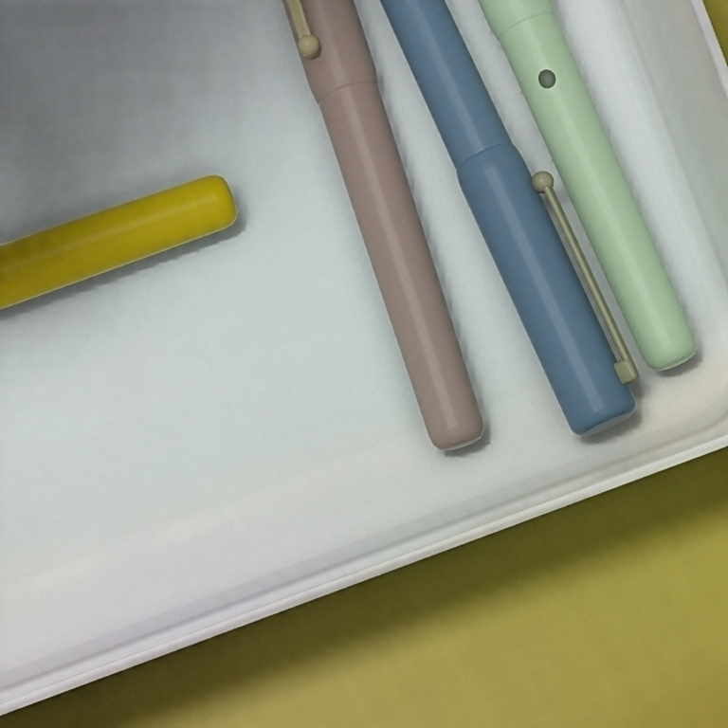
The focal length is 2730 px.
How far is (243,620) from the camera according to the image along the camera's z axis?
0.516 meters

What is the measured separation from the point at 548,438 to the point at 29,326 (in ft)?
0.365

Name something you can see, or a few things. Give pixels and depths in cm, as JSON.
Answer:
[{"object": "blue fountain pen", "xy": [444, 73], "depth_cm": 57.0}, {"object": "yellow fountain pen", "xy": [33, 262], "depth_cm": 56.4}, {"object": "mint green fountain pen", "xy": [664, 340], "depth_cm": 56.0}, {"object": "pink fountain pen", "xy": [426, 362], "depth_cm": 56.0}]

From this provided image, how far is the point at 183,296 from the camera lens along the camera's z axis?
575 mm

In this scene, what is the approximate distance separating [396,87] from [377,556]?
0.107 meters

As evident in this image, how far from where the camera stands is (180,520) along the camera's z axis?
56.6 centimetres

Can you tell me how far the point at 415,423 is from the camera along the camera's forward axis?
1.869 feet

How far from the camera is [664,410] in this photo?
1.869 ft

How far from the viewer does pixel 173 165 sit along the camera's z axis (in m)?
0.581

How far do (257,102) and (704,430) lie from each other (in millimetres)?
118

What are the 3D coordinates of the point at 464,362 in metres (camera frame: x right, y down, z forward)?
(0.021, 0.000, 0.563)

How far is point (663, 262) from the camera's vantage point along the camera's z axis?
57.6cm

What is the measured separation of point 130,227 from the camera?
565 mm

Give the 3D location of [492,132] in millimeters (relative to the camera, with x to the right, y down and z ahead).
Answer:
(27, -48, 568)

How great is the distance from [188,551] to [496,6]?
0.430 feet
